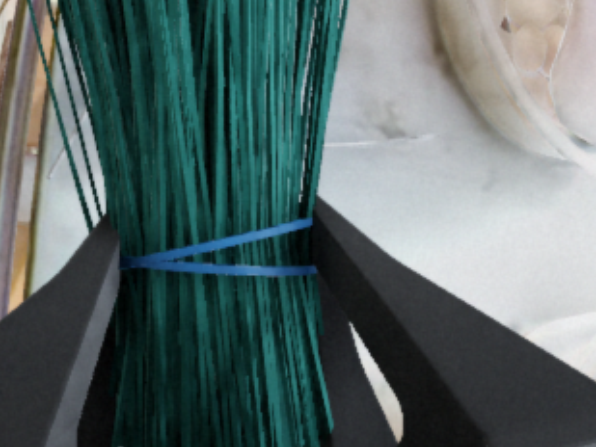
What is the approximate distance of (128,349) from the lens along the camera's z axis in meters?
0.101

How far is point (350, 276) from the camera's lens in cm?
9.3

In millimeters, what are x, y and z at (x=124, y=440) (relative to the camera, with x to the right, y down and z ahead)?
(-29, 39, 101)

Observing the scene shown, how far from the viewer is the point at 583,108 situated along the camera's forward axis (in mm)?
183

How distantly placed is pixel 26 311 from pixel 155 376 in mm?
30

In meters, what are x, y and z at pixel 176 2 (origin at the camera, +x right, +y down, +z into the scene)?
(-0.019, -0.036, 0.093)

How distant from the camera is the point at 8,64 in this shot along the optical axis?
0.162 meters

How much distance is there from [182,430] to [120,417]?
0.013m

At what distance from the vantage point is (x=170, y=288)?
0.323 ft

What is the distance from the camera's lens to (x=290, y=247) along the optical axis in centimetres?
10.7

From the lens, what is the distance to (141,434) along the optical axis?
98 mm

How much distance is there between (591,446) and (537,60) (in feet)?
0.549

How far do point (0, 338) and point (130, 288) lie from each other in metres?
0.034

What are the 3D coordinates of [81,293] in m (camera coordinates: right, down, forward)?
(-0.030, 0.010, 0.081)

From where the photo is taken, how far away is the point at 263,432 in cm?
9.6

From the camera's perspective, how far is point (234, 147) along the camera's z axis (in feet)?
0.323

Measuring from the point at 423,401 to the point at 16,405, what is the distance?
45 millimetres
